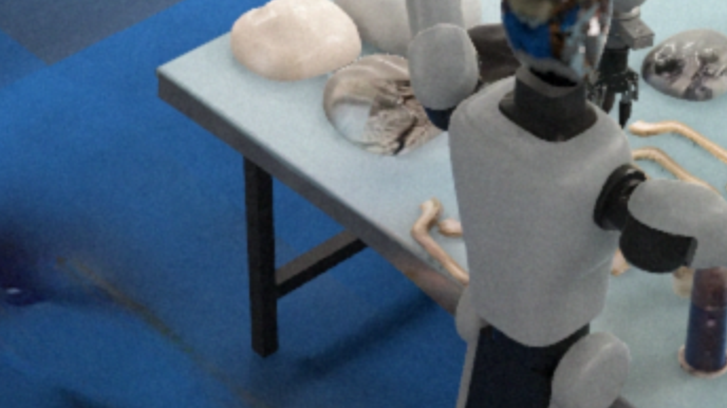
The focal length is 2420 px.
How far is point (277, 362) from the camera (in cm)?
510.3
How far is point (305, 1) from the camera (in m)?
4.731
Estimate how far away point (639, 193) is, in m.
3.455
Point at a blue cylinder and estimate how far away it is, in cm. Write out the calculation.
Position in the image: (711, 341)
Opposite edges: (684, 339), (726, 339)
Apparent size = 726 - 684 = 42 px
Physical size ~ 6.8 cm
Distance = focal length * physical size / apparent size = 2420 * 6.8 / 42 = 391.8 cm
